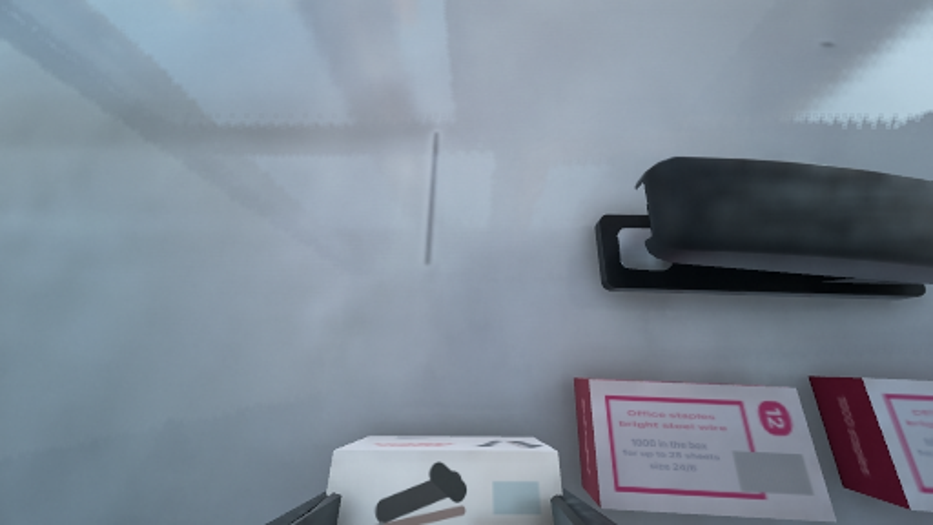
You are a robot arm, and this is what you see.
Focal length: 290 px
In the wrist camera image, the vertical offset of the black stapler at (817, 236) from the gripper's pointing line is 65 millimeters up.
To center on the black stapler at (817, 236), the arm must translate right.
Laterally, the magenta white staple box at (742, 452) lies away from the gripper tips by 90 millimeters right.
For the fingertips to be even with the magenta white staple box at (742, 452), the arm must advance 8 millimeters.
